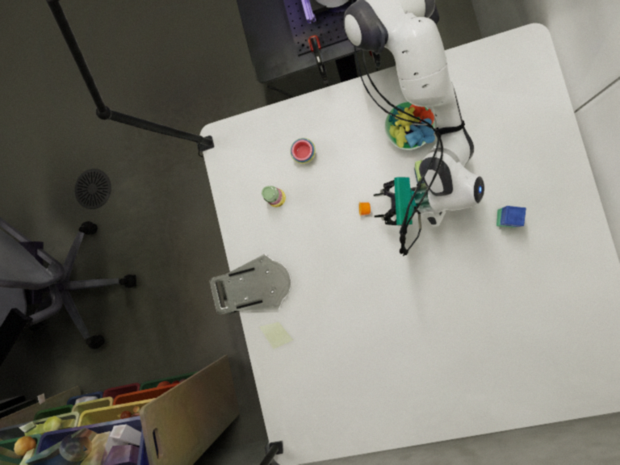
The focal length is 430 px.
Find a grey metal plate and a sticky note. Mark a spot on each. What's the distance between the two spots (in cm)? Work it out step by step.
Grey metal plate: pixel (245, 291), depth ≈ 148.2 cm
Sticky note: pixel (271, 330), depth ≈ 147.6 cm
Difference across the image ≈ 16.1 cm
Depth difference = 148.2 - 147.6 = 0.6 cm
Distance = sqrt(difference across the image^2 + depth difference^2) = sqrt(16.1^2 + 0.6^2) = 16.1 cm
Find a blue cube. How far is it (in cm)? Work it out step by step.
Pixel: (506, 219)
Opposite edges: (501, 215), (524, 217)
Span in the image = sqrt((524 - 501)^2 + (217 - 215)^2) = 23 px
True span ≈ 6.4 cm
Depth = focal length * true span / span in the image = 430 * 6.4 / 23 = 119.7 cm
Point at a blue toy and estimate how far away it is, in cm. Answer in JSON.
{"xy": [413, 137], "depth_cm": 131.9}
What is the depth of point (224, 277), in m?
1.497
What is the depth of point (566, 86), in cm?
135.8
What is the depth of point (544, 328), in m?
1.330
